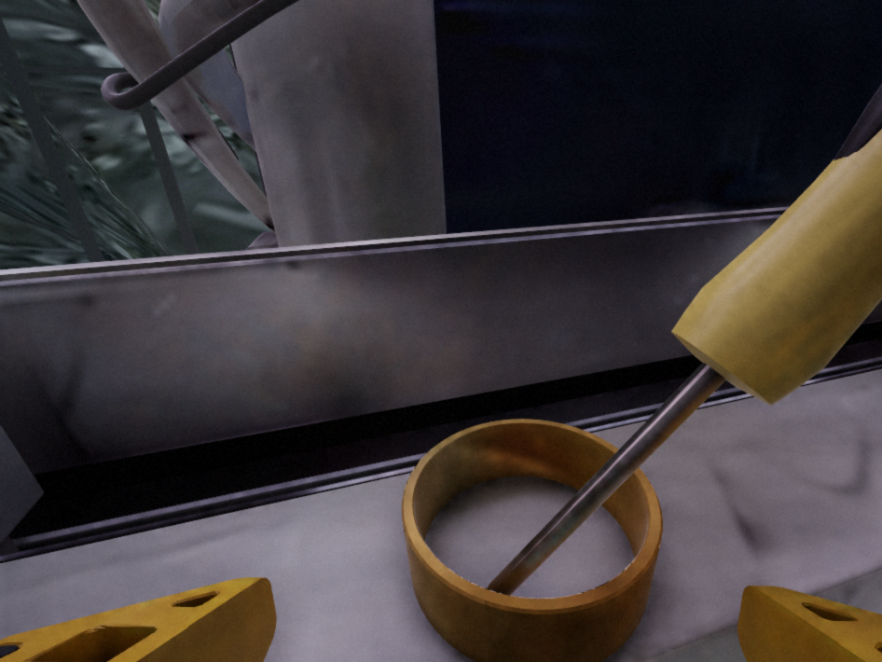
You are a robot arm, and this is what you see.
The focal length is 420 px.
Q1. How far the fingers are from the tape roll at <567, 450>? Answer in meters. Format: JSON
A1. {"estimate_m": 0.065}

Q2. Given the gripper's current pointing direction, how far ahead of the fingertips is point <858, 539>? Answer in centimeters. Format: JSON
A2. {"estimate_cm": 4.3}

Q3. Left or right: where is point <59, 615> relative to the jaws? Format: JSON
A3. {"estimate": "left"}

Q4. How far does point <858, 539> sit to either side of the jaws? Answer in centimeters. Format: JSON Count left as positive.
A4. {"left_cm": -10.8}

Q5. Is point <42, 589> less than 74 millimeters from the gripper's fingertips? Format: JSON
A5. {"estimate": false}

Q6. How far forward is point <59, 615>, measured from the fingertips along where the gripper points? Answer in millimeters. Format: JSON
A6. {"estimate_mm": 15}

